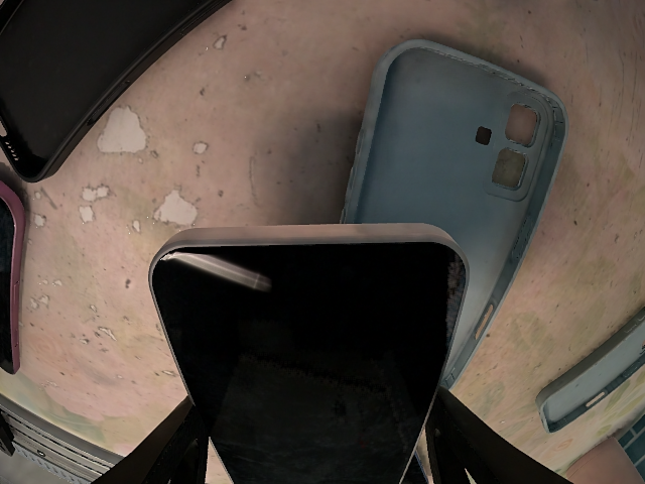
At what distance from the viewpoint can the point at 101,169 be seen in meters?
0.102

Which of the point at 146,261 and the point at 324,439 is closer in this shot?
the point at 324,439

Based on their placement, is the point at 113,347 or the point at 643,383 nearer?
the point at 113,347

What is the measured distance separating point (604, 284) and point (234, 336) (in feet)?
0.638

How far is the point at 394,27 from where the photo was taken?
3.48 inches

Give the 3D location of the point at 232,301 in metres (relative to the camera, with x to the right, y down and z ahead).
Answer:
(-0.019, 0.013, 0.067)

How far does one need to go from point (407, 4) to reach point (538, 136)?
0.222 feet

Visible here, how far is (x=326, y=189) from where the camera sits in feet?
0.364

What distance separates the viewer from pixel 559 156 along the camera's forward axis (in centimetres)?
9.5

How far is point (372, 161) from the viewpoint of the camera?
0.104 meters

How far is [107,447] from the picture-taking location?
18.6 centimetres

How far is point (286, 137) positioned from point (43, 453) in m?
0.393

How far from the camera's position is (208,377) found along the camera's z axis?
0.078 m

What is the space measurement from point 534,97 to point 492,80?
0.020m

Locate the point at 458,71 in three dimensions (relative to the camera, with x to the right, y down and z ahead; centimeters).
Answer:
(4.4, -5.5, 9.1)

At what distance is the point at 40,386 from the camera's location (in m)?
0.156

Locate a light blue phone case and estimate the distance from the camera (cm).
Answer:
(446,188), 10.9 cm

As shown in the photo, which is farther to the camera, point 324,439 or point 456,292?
point 324,439

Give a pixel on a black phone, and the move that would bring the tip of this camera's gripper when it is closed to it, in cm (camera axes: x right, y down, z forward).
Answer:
(251, 343), offset (-1.4, -2.8, -2.0)
